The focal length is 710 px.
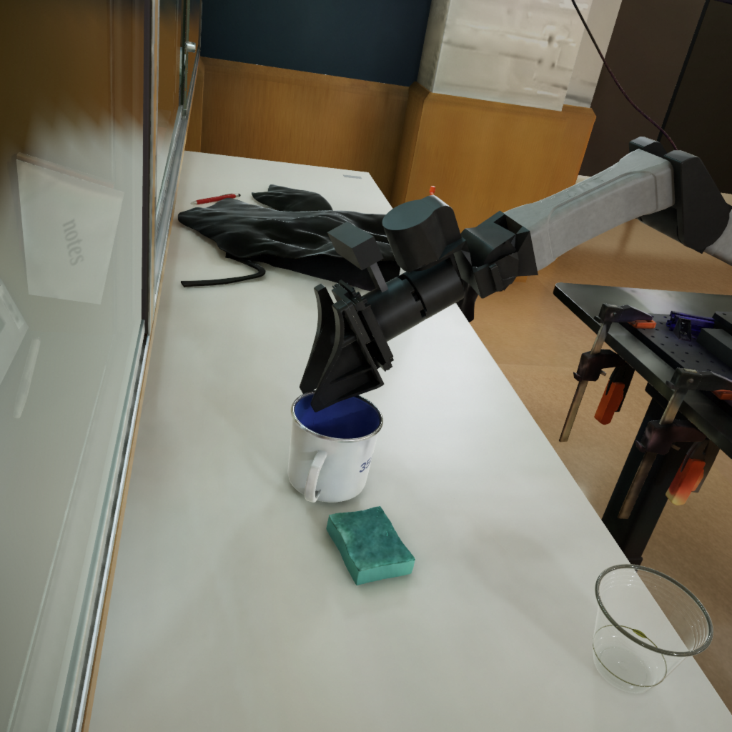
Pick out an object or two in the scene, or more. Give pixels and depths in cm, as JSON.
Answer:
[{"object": "clear plastic cup", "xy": [639, 619], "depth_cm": 64.3}, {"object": "green sponge", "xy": [367, 540], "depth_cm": 69.0}]

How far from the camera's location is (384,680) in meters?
0.579

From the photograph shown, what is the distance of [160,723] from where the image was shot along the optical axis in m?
0.517

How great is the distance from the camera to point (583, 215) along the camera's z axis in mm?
779

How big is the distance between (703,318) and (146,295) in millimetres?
850

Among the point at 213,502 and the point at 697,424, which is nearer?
the point at 213,502

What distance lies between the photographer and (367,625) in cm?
62.5

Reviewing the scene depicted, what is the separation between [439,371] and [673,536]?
1.340m

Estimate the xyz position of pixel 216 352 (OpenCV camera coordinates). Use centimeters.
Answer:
(-21.1, -1.9, 100.1)

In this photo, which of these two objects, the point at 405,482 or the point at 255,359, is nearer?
the point at 405,482

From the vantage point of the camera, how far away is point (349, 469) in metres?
0.736

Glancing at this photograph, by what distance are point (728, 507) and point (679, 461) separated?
133.3 centimetres

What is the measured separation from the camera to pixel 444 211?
726 mm

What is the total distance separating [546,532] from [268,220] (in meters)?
0.870

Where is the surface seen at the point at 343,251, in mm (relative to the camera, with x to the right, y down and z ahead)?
(-24, -119, 746)

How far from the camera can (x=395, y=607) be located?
0.648m

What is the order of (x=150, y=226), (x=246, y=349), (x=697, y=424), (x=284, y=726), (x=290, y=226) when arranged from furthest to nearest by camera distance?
(x=290, y=226), (x=246, y=349), (x=697, y=424), (x=150, y=226), (x=284, y=726)

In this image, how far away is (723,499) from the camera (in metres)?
2.250
